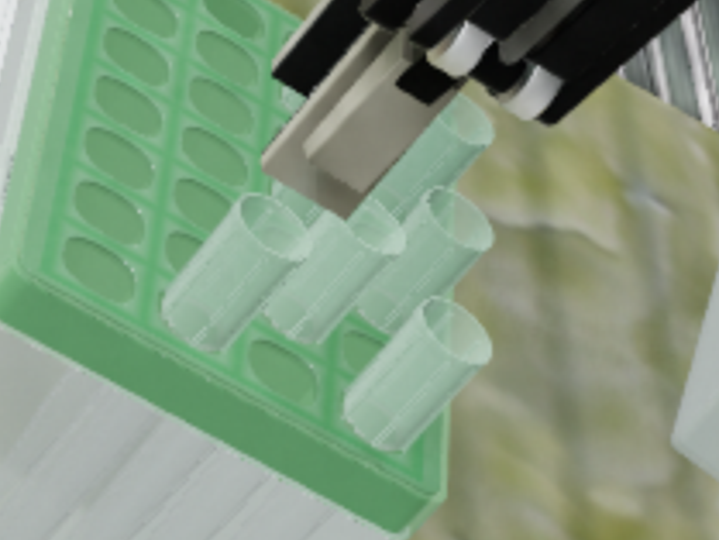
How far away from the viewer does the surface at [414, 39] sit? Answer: 0.481 m
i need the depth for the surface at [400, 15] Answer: 0.499 m
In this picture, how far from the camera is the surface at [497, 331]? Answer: 0.888 m
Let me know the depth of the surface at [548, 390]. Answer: 0.883 m
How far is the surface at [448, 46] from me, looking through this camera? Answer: 0.478 m
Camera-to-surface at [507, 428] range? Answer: 0.858 m
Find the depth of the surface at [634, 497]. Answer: 0.872 m
